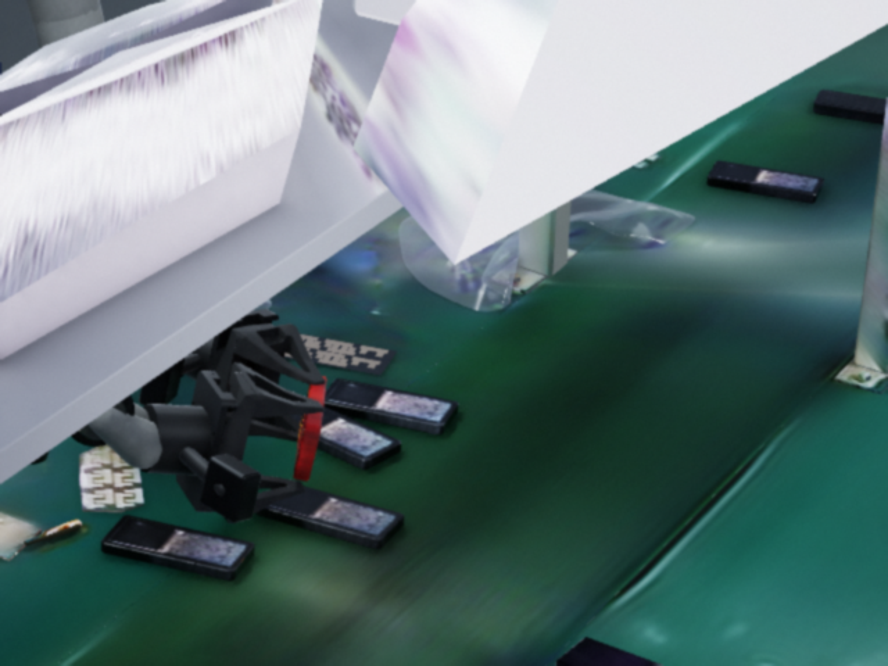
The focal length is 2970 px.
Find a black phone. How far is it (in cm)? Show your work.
Location: (801, 182)
Opposite edges: (709, 172), (821, 191)
Apparent size = √((821 − 709)² + (191 − 172)²) = 114 px
Real size ≈ 12.8 cm
Depth = focal length × real size ÷ apparent size = 2970 × 12.8 ÷ 114 = 333.5 cm
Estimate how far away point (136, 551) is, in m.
2.563
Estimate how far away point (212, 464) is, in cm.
236.4
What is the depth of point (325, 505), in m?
2.646
